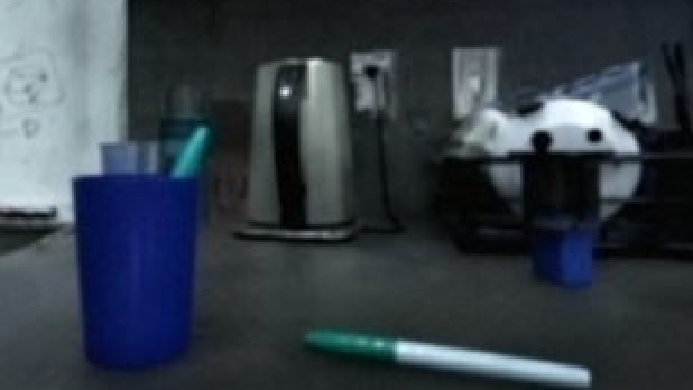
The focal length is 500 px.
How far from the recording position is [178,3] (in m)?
0.796

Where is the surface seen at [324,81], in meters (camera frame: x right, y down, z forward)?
(-0.042, -0.154, 0.648)

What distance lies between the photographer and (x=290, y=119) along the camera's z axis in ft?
1.839

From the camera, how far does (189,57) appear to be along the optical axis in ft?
2.646

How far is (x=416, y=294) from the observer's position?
42.9cm

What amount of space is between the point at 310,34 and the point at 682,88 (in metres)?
0.502

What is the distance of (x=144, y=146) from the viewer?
0.724m

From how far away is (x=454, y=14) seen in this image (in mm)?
828

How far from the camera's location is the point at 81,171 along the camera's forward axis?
3.028ft

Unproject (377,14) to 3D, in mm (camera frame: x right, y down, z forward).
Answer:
(36, -306, 820)

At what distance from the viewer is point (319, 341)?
296mm
